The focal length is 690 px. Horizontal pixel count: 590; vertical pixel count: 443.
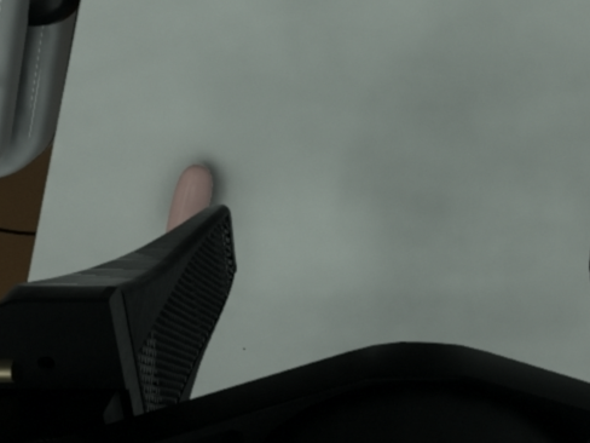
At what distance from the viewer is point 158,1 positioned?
22.4 cm

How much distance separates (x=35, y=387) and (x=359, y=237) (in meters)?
0.140

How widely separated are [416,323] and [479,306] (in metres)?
0.025

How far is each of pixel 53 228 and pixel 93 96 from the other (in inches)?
2.18

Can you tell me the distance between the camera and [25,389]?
0.448 ft

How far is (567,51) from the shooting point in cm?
21.1

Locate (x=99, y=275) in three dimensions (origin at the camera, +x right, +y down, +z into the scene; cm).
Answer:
(-3.7, 1.0, 14.4)

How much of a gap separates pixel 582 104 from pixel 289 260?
0.120 metres

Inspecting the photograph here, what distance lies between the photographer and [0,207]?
3.854ft

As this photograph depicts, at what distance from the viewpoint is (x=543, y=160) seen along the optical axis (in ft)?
0.754

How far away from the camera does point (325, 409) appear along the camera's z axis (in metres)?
0.099

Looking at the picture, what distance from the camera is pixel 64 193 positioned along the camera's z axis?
263mm

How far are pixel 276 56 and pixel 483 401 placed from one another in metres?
0.157

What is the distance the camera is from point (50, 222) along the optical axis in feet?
0.883

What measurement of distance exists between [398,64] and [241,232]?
0.282ft

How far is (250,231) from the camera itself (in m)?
0.260

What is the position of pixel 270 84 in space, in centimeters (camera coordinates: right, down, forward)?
(-0.8, -4.6, 23.2)

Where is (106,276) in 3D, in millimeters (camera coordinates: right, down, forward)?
(-35, 10, 143)
